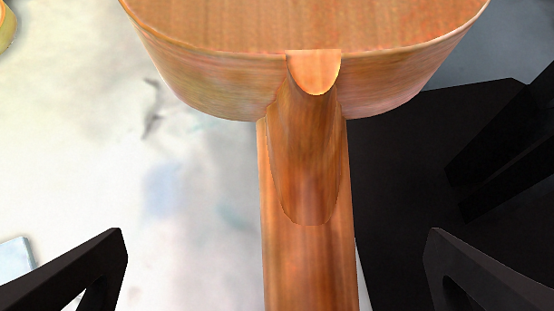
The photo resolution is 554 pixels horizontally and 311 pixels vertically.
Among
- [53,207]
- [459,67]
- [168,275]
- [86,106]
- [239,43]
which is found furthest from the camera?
[459,67]

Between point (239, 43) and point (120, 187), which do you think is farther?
point (120, 187)

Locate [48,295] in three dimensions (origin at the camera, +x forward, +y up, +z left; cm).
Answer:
(8.4, -3.1, 5.1)

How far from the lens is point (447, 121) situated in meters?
0.979

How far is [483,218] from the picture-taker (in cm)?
82.4

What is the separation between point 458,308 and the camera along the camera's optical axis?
10.5 centimetres

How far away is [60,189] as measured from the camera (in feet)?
1.095

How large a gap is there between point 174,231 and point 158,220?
18 millimetres

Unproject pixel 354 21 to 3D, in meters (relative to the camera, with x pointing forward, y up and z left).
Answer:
(0.133, 0.048, -0.027)

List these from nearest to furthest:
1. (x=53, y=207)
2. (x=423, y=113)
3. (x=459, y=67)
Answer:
(x=53, y=207), (x=423, y=113), (x=459, y=67)

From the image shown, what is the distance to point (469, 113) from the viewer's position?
0.987 m

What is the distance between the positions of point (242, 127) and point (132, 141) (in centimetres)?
10.4

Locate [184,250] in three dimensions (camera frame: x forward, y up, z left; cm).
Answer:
(30.9, -7.9, 7.6)

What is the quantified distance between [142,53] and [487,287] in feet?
1.281

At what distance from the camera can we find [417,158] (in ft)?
3.070

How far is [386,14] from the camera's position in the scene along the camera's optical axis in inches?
5.25

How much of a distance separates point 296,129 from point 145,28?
0.213ft

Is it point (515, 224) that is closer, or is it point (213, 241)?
point (213, 241)

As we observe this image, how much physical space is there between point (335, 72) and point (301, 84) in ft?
0.041

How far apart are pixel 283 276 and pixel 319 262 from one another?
0.62 inches

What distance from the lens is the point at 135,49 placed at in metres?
0.400

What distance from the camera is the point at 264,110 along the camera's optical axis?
0.170 m
